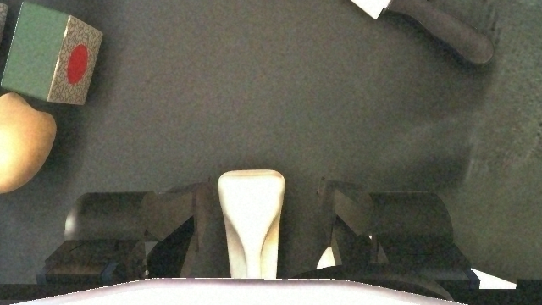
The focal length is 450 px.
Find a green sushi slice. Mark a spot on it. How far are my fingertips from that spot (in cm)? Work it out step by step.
Where the fingertips would meet: at (265, 194), depth: about 19.5 cm
Green sushi slice: at (48, 36), depth: about 18.3 cm
Ahead = object depth - fingertip depth = 18.3 - 19.5 = -1.2 cm
Right of the fingertips: about -8.9 cm
Down from the fingertips: about -6.6 cm
Straight-line distance = sqrt(ahead^2 + right^2 + down^2) = sqrt((-1.2)^2 + (-8.9)^2 + (-6.6)^2) = 11.1 cm
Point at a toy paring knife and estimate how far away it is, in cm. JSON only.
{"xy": [425, 15], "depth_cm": 20.8}
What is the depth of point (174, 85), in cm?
22.2
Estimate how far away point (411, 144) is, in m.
0.224
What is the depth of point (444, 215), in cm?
11.5
